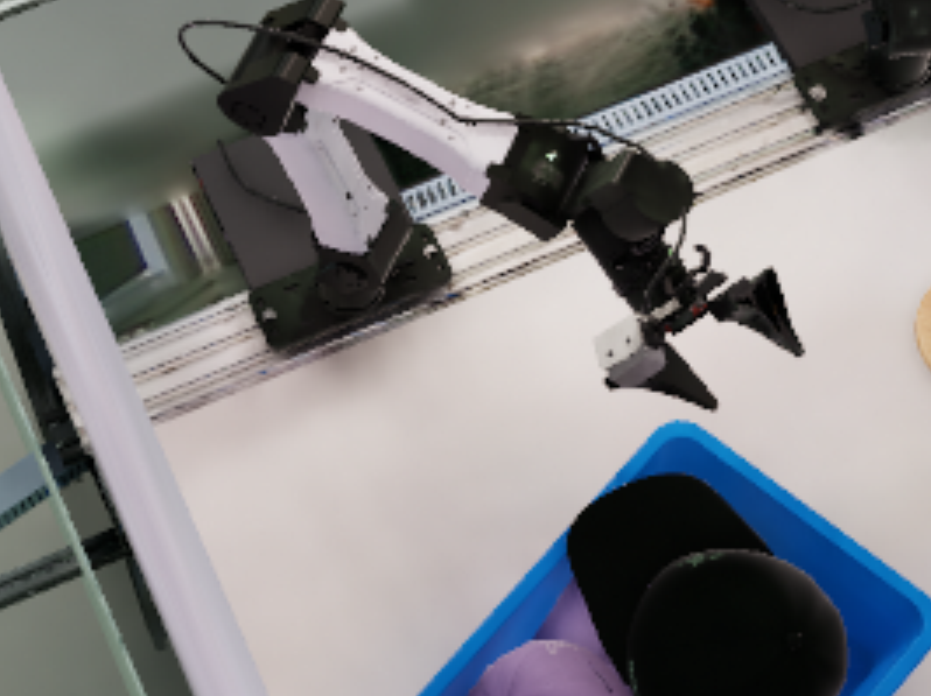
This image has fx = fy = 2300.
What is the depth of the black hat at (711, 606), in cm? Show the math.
Physical span ≈ 17.6 cm
Edge pixels: (630, 688), (769, 549)
Span in the image = √((769 - 630)² + (688 - 549)²) = 197 px
Depth = focal length · physical span / span in the image = 2300 · 17.6 / 197 = 205.5 cm
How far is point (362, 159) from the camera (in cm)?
237.6
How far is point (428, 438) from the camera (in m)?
2.264
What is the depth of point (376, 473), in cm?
225.4
